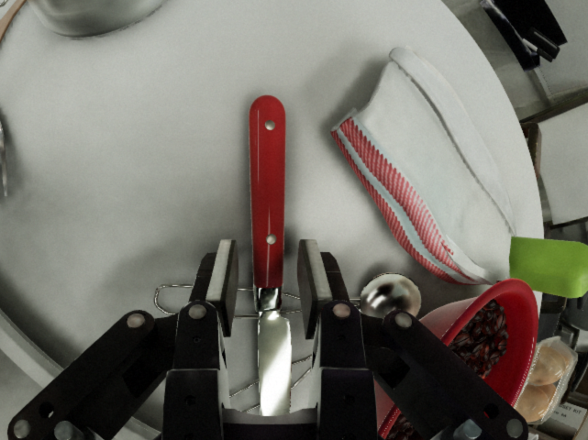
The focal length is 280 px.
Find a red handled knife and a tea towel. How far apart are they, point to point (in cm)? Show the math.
Red handled knife: at (277, 392), depth: about 12.6 cm
Tea towel: at (408, 159), depth: about 11.0 cm
Offset in the image plane: about 13.0 cm
Depth offset = 12.6 - 11.0 = 1.6 cm
Distance = sqrt(offset in the image plane^2 + depth offset^2) = sqrt(13.0^2 + 1.6^2) = 13.1 cm
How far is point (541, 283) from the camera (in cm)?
12.6
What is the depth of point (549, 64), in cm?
44.9
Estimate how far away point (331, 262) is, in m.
0.107
